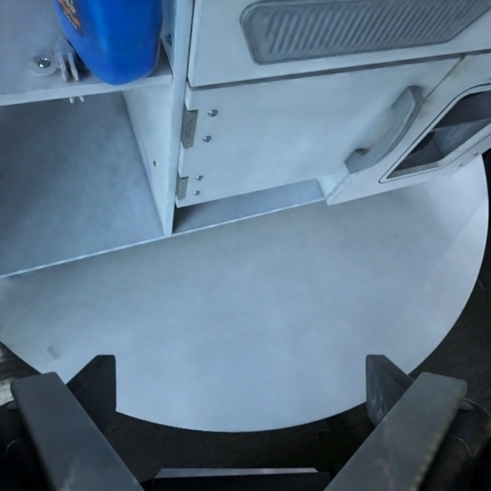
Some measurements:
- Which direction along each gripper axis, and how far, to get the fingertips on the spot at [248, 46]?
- Right 0.003m, up 0.161m, forward 0.097m.
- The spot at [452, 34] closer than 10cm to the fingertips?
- No.
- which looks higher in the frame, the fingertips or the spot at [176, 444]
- The fingertips.
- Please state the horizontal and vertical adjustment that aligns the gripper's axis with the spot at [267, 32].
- Right 0.015m, up 0.167m.
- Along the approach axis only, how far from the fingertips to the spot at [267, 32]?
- Approx. 0.094m.
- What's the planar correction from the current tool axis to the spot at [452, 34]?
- Right 0.158m, up 0.196m.
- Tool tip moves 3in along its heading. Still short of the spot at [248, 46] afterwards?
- Yes.
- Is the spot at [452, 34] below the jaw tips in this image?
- No.
